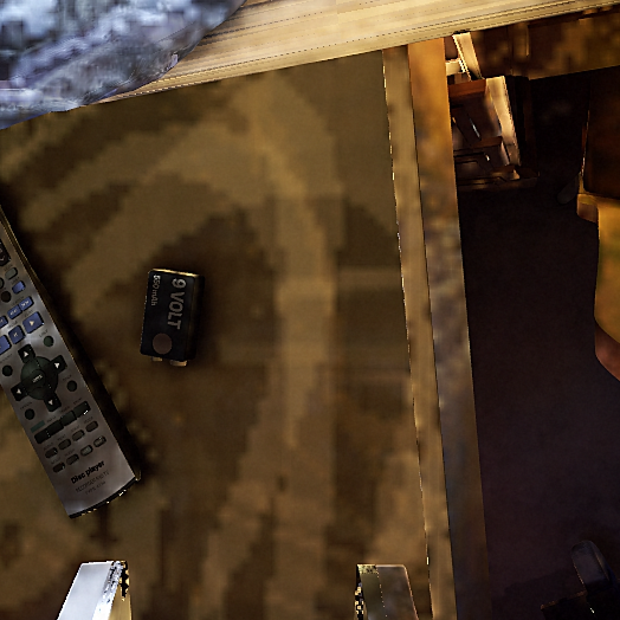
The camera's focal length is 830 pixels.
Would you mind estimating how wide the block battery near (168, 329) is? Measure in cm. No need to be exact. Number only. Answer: 3
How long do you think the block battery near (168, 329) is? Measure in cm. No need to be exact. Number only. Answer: 5
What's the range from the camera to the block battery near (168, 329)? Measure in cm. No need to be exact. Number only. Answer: 43
